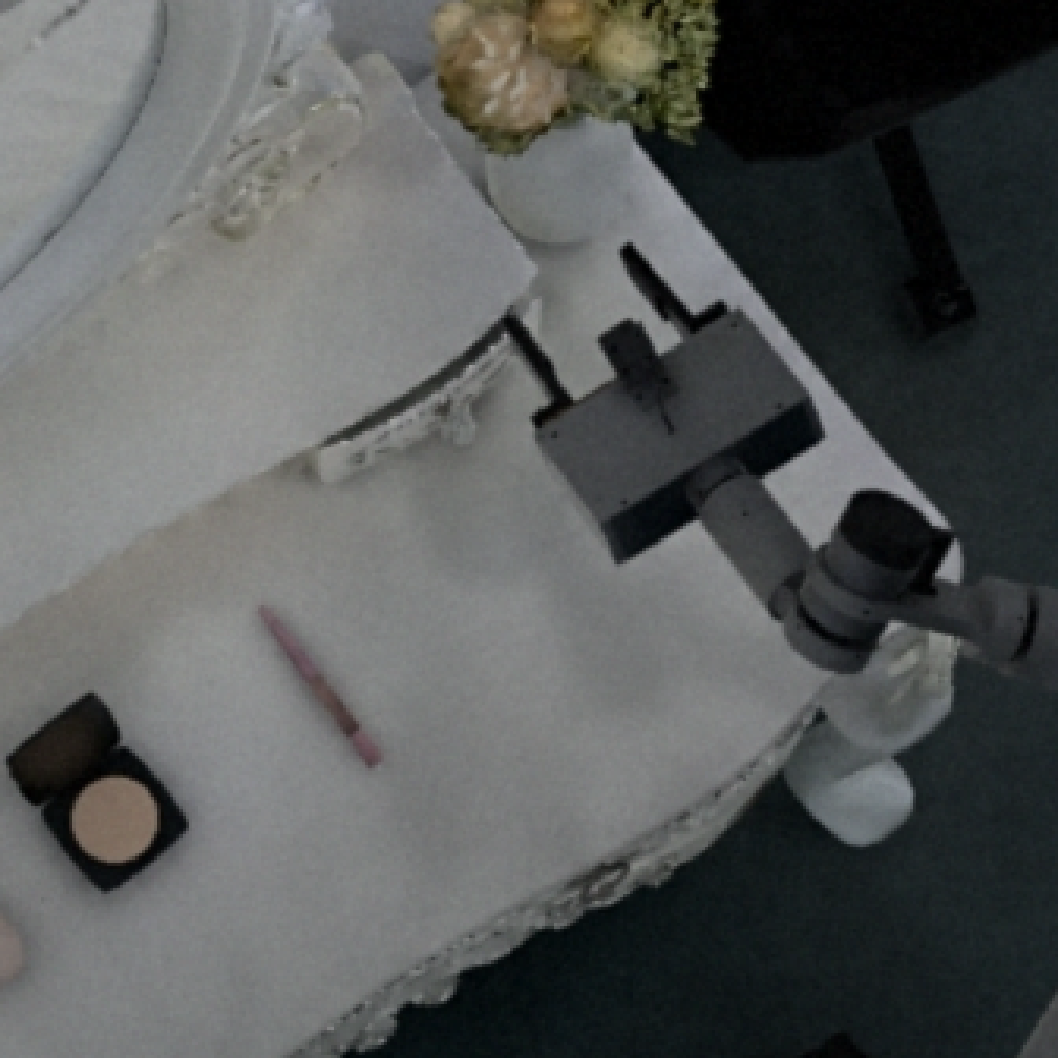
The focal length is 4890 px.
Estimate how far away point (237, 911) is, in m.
2.900
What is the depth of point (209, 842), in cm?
291.4
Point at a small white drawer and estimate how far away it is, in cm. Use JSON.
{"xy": [423, 404], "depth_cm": 292.5}
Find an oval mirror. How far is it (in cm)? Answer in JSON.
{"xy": [67, 124], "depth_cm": 264.0}
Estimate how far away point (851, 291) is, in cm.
380.8
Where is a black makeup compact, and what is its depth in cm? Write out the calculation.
Position in the image: (92, 795)
Edge pixels: (50, 829), (141, 761)
Size in the image = √((141 - 50)² + (829 - 761)²) = 114 px
Physical size ≈ 6.7 cm
Depth = focal length · physical size / size in the image = 4890 · 6.7 / 114 = 287.4 cm
